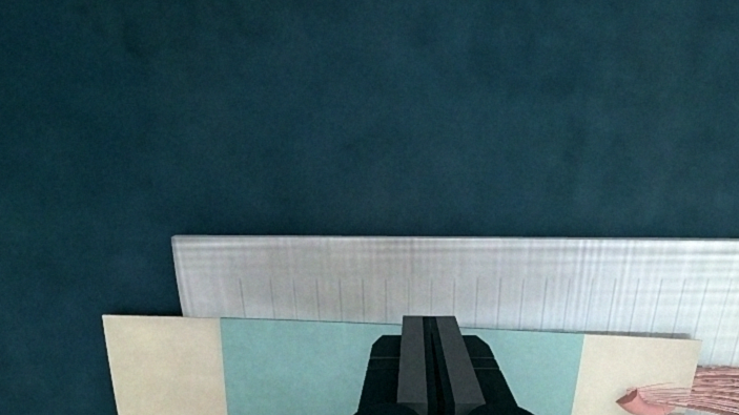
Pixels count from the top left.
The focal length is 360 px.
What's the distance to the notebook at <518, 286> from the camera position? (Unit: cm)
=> 12.0 cm
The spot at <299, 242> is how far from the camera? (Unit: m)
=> 0.124 m
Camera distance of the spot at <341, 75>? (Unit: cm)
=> 11.2 cm
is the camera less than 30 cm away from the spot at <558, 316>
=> yes
